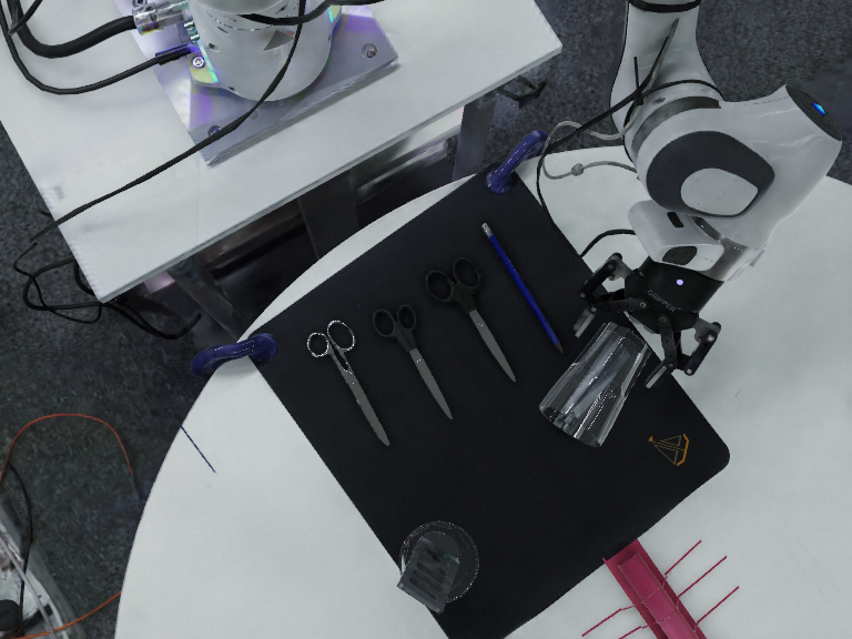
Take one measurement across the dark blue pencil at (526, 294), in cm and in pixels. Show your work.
True span ≈ 17.4 cm
Edge pixels: (483, 224), (564, 354)
Apparent span = √((564 - 483)² + (354 - 224)²) = 153 px
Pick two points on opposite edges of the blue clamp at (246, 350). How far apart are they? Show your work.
True span ≈ 10.1 cm
Edge pixels: (191, 370), (277, 340)
Apparent span = √((277 - 191)² + (370 - 340)²) = 91 px
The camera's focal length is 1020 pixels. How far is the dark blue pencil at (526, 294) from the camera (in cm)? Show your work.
Depth = focal length × true span / apparent span = 1020 × 17.4 / 153 = 116.0 cm
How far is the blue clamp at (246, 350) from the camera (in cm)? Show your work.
Depth = focal length × true span / apparent span = 1020 × 10.1 / 91 = 113.2 cm
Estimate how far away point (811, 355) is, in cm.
115.4
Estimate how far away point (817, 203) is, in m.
1.185
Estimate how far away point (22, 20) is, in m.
0.925
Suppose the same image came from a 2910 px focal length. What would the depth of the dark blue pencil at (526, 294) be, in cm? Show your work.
Depth = focal length × true span / apparent span = 2910 × 17.4 / 153 = 330.9 cm
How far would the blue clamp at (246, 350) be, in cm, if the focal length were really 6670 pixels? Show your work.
Depth = focal length × true span / apparent span = 6670 × 10.1 / 91 = 740.3 cm
